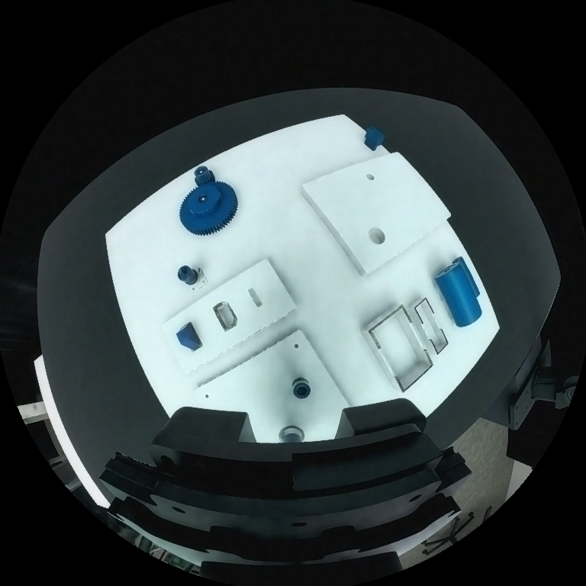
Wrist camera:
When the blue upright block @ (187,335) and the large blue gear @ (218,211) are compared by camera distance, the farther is the large blue gear.
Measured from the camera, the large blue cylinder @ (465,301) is 14.8 centimeters away.
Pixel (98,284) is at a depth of 17.9 centimeters.
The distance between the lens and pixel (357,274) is 18.1 centimeters.
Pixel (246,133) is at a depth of 22.0 centimeters.
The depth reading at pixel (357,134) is 21.6 centimeters.
